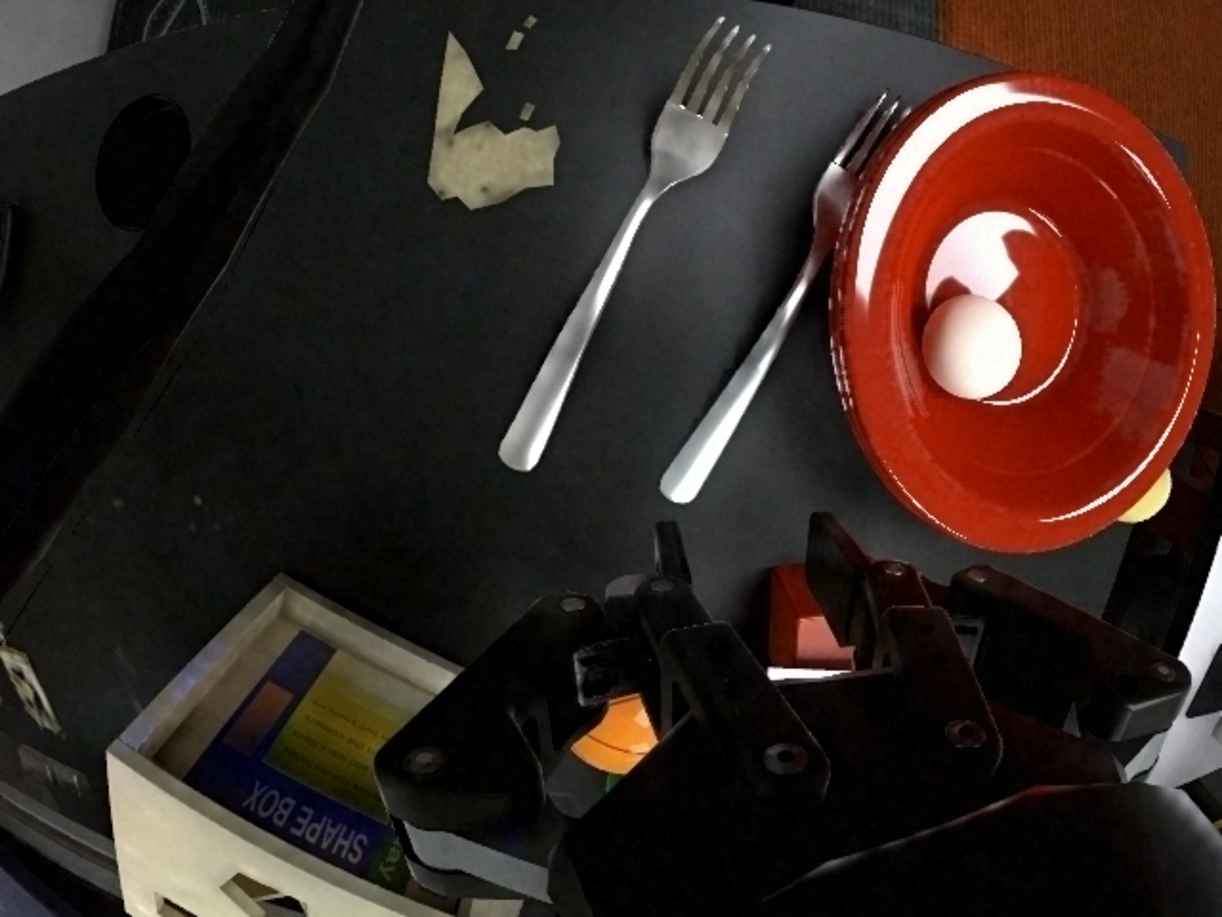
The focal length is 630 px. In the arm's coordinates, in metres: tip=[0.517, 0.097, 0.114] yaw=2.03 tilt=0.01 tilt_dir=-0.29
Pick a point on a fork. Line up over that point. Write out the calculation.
Fork: at (684, 142)
Spot straight below the gripper: (705, 459)
Gap right in the image ≈ -0.006 m
Gap up in the image ≈ 0.123 m
Image right, in the arm's axes = (cos(yaw), sin(yaw)) = (cos(2.03), sin(2.03)) = (-0.443, 0.896)
Image up, in the arm's axes = (-sin(yaw), cos(yaw)) = (-0.896, -0.443)
Move = gap right × image right + gap up × image up = -0.006 × (-0.443, 0.896) + 0.123 × (-0.896, -0.443) = (-0.108, -0.060) m
New position = tip + move = (0.517, 0.097) + (-0.108, -0.060) = (0.409, 0.037) m
Distance to move = √((-0.108)² + (-0.060)²) = 0.124 m
Lined up before the move (within 0.02 m)? 0.124 ≥ 0.02, so no
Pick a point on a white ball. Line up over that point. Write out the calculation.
White ball: at (965, 331)
Spot straight below the gripper: (705, 459)
Gap right in the image ≈ 0.089 m
Gap up in the image ≈ 0.056 m
Image right, in the arm's axes = (cos(yaw), sin(yaw)) = (cos(2.03), sin(2.03)) = (-0.443, 0.896)
Image up, in the arm's axes = (-sin(yaw), cos(yaw)) = (-0.896, -0.443)
Move = gap right × image right + gap up × image up = 0.089 × (-0.443, 0.896) + 0.056 × (-0.896, -0.443) = (-0.090, 0.055) m
New position = tip + move = (0.517, 0.097) + (-0.090, 0.055) = (0.427, 0.152) m
Distance to move = √((-0.090)² + 0.055²) = 0.105 m
Lined up before the move (within 0.02 m)? 0.105 ≥ 0.02, so no
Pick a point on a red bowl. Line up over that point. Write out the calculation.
Red bowl: at (1016, 148)
Spot straight below the gripper: (705, 459)
Gap right in the image ≈ 0.113 m
Gap up in the image ≈ 0.125 m
Image right, in the arm's axes = (cos(yaw), sin(yaw)) = (cos(2.03), sin(2.03)) = (-0.443, 0.896)
Image up, in the arm's axes = (-sin(yaw), cos(yaw)) = (-0.896, -0.443)
Move = gap right × image right + gap up × image up = 0.113 × (-0.443, 0.896) + 0.125 × (-0.896, -0.443) = (-0.162, 0.046) m
New position = tip + move = (0.517, 0.097) + (-0.162, 0.046) = (0.355, 0.143) m
Distance to move = √((-0.162)² + 0.046²) = 0.168 m
Lined up before the move (within 0.02 m)? 0.168 ≥ 0.02, so no
